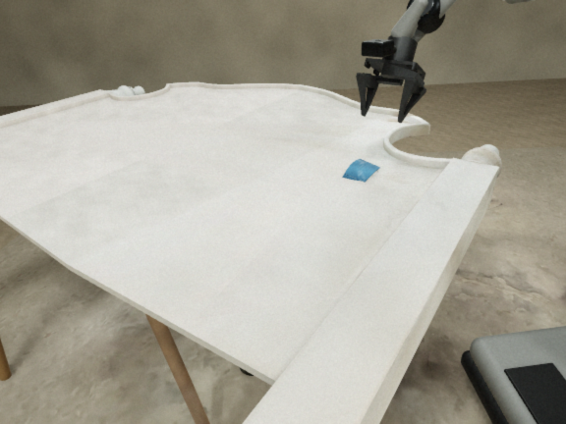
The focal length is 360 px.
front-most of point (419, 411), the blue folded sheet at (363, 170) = blue folded sheet at (363, 170)
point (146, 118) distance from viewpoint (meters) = 1.204
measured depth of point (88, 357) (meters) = 1.454
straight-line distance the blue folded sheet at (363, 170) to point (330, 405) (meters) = 0.499
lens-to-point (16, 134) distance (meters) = 1.175
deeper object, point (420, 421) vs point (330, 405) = point (420, 421)
